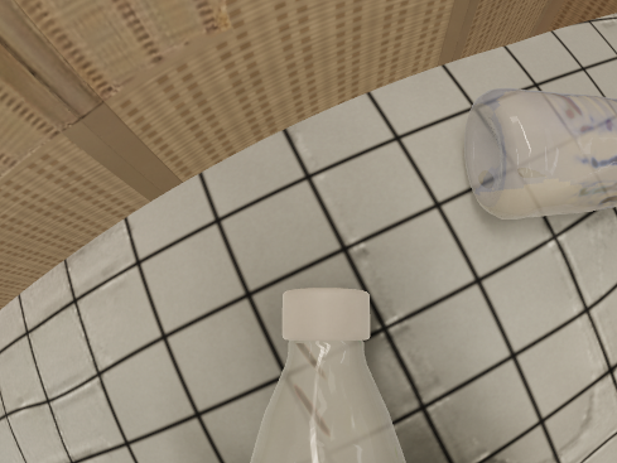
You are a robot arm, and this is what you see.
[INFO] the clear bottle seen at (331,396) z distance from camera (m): 0.10
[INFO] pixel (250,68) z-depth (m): 0.41
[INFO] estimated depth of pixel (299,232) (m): 0.17
